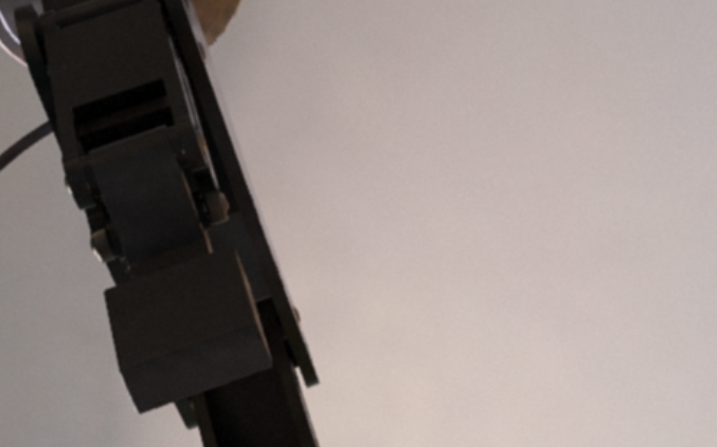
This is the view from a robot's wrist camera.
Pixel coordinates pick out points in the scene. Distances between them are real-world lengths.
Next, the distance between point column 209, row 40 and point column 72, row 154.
Close to 14.1 centimetres.
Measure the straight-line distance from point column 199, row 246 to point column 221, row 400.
My estimate is 7.3 centimetres.
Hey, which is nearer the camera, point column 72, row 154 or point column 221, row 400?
Point column 72, row 154.
